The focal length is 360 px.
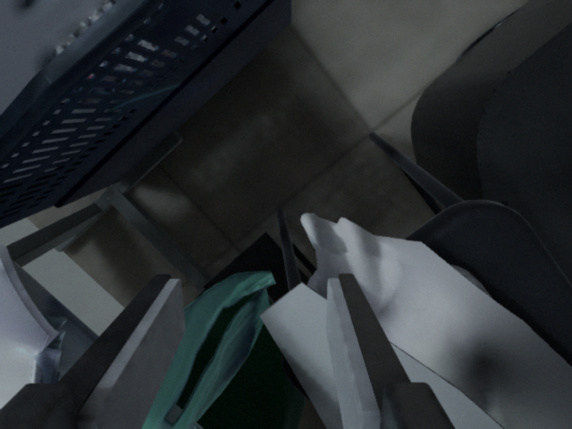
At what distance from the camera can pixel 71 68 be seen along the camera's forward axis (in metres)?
0.294

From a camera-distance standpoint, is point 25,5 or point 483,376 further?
point 25,5

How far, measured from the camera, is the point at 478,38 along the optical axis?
2.584 ft

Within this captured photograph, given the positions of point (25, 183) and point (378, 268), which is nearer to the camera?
point (378, 268)

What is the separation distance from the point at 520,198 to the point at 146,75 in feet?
1.704

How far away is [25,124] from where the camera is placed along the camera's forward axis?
12.43 inches

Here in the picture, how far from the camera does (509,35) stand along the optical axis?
0.583 metres

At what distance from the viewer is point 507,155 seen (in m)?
0.483

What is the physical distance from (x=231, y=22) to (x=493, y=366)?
52.2 centimetres

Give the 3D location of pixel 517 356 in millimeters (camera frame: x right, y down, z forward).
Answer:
(202, 123, 315)

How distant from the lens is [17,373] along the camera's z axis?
130 millimetres

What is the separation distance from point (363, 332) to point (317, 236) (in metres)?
0.214

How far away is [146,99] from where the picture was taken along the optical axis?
0.522 meters

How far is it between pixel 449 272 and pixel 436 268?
1.1 cm

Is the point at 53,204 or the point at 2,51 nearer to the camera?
the point at 2,51

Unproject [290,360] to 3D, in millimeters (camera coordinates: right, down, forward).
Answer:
(3, 127, 313)

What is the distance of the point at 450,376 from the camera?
321mm
